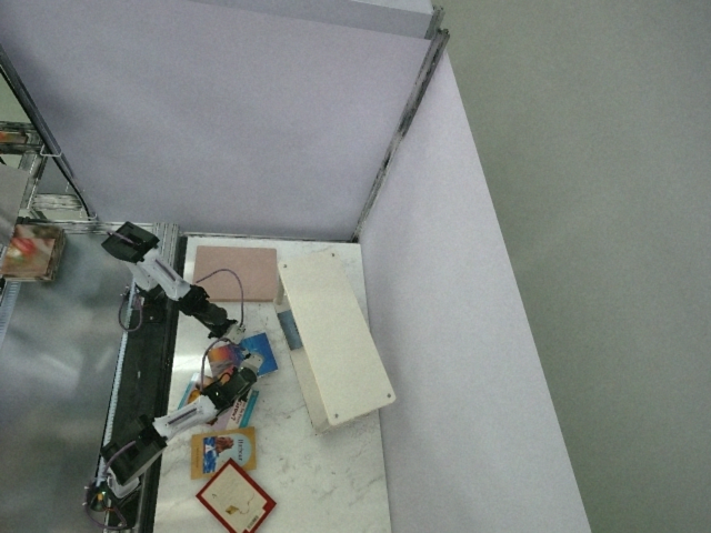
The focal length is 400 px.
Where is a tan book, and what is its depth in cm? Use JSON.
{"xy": [237, 443], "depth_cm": 127.9}
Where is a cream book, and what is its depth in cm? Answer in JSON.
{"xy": [233, 506], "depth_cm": 119.0}
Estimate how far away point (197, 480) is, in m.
1.22
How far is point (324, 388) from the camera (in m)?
1.08
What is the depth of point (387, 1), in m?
1.38
